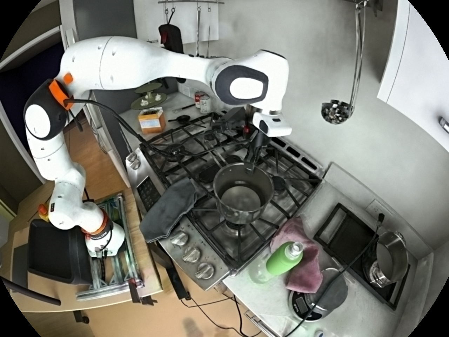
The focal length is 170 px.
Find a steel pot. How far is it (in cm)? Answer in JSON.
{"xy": [246, 199], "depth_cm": 55.1}
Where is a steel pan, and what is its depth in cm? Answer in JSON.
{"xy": [385, 256], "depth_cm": 40.3}
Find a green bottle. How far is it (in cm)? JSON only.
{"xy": [294, 251], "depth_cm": 32.6}
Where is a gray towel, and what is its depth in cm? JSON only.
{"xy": [161, 221], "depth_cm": 57.7}
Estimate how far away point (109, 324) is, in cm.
76.7
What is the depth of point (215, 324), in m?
0.90
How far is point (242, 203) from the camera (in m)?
0.54
